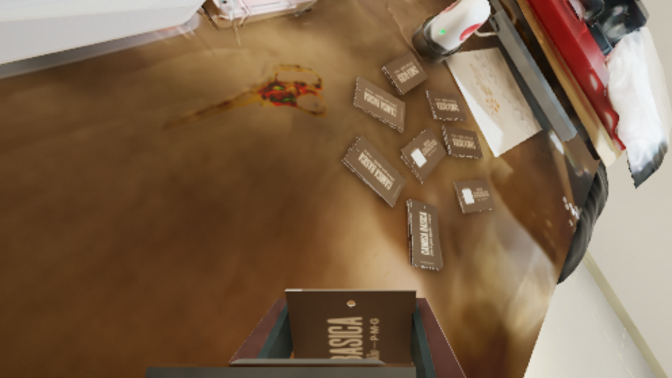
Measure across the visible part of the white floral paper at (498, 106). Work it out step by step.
True span ≈ 21.0 cm
Edge pixels: (469, 51), (518, 143)
Apparent span = √((518 - 469)² + (143 - 51)²) = 104 px
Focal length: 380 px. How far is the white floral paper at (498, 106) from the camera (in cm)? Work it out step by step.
Distance = focal length · true span / apparent span = 380 · 21.0 / 104 = 76.7 cm
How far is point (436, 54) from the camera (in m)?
0.63
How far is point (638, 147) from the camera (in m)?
0.72
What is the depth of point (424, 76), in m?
0.62
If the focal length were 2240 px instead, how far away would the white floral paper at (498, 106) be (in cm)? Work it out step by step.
Distance = focal length · true span / apparent span = 2240 · 21.0 / 104 = 452.3 cm
